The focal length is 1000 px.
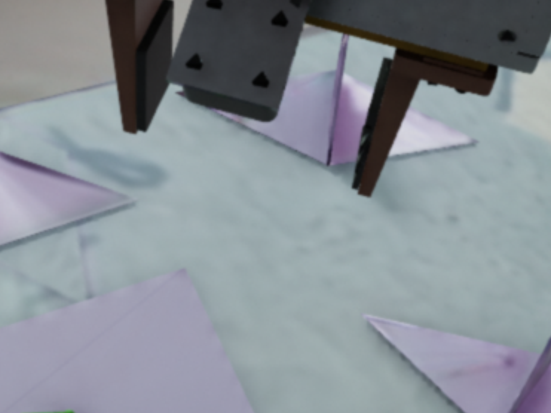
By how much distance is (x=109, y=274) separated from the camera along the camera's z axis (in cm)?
41.8

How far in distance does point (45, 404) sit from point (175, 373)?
0.049 meters

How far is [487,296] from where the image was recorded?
0.428 meters

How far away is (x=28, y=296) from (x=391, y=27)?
22.0 centimetres

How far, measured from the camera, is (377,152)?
0.972 feet

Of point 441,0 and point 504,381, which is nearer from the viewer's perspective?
point 441,0

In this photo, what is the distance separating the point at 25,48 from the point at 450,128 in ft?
2.598

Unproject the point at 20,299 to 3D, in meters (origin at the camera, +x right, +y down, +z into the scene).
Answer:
(-0.101, 0.036, 0.407)

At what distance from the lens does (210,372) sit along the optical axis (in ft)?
1.286

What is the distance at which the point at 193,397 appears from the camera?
0.385 meters

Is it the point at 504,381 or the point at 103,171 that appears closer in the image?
the point at 504,381

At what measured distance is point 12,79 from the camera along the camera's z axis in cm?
113.7

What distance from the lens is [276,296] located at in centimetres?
41.9

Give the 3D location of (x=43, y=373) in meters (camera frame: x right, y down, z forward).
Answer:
(-0.086, 0.062, 0.386)

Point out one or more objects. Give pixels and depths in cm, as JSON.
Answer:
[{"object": "lilac paper square", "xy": [193, 397], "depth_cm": 38.5}]

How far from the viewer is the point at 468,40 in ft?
0.799

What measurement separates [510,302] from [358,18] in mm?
216

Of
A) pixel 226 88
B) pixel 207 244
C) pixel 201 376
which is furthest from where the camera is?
pixel 207 244
